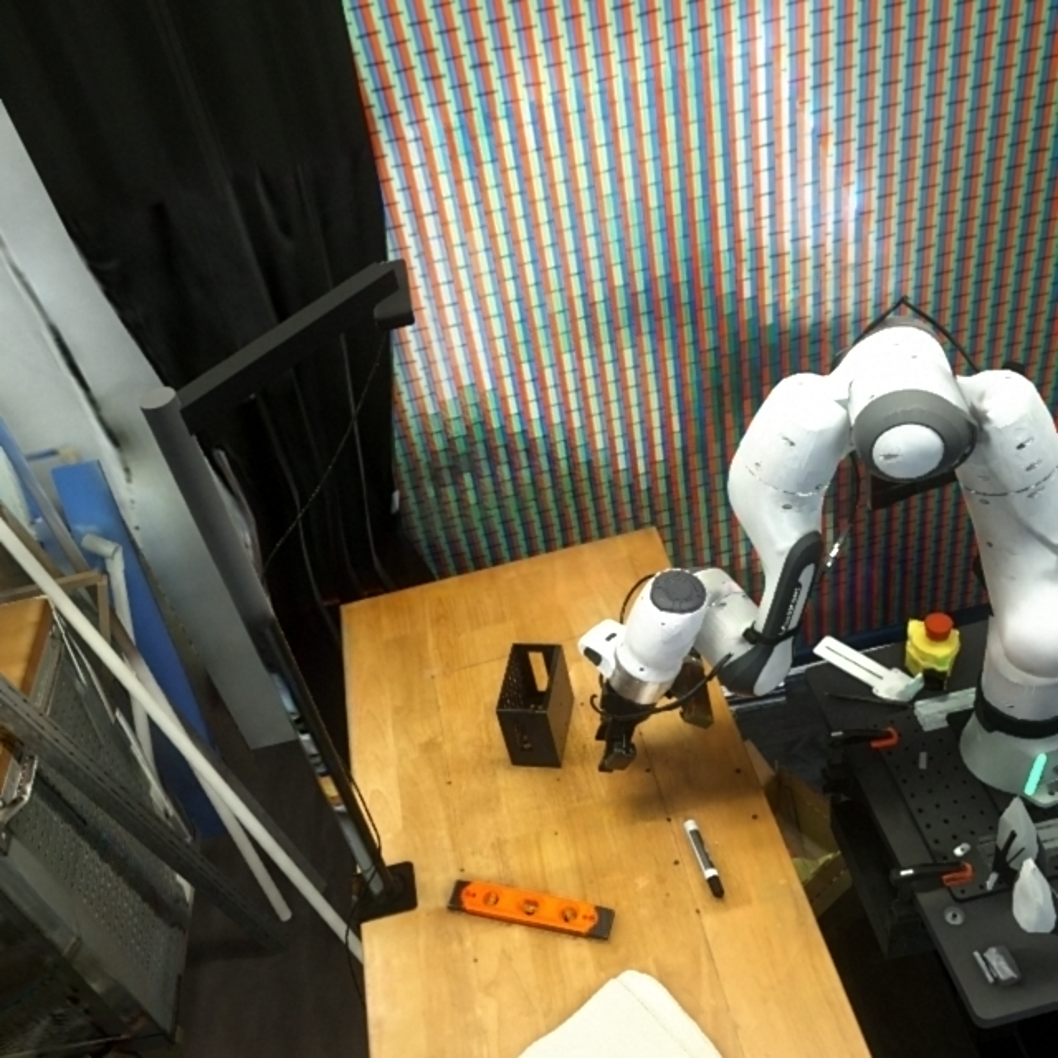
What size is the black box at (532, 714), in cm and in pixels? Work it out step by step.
True span ~ 19.1 cm
Edge pixels: (523, 766), (546, 643)
Span in the image = sqrt((546 - 523)**2 + (766 - 643)**2) = 125 px
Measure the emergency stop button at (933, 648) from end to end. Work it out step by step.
True span ~ 11.8 cm
Edge pixels: (933, 613), (933, 690)
Span in the image = 690 - 613 = 77 px
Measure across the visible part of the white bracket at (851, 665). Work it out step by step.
True span ~ 17.3 cm
Edge pixels: (813, 650), (917, 692)
Span in the image = sqrt((917 - 813)**2 + (692 - 650)**2) = 112 px
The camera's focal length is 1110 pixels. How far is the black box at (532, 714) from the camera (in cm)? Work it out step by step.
Depth = focal length * true span / span in the image = 1110 * 19.1 / 125 = 169.6 cm
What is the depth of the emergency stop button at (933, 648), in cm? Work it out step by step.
Depth = focal length * true span / span in the image = 1110 * 11.8 / 77 = 170.1 cm
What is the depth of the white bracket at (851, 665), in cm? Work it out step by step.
Depth = focal length * true span / span in the image = 1110 * 17.3 / 112 = 171.5 cm
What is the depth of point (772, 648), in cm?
134.7
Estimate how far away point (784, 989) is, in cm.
138.3
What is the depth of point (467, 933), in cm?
151.4
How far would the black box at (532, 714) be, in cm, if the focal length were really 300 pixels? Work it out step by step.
Depth = focal length * true span / span in the image = 300 * 19.1 / 125 = 45.8 cm
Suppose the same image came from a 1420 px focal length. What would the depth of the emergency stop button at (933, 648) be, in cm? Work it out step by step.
Depth = focal length * true span / span in the image = 1420 * 11.8 / 77 = 217.6 cm
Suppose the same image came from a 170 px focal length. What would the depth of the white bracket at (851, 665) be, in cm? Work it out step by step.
Depth = focal length * true span / span in the image = 170 * 17.3 / 112 = 26.3 cm
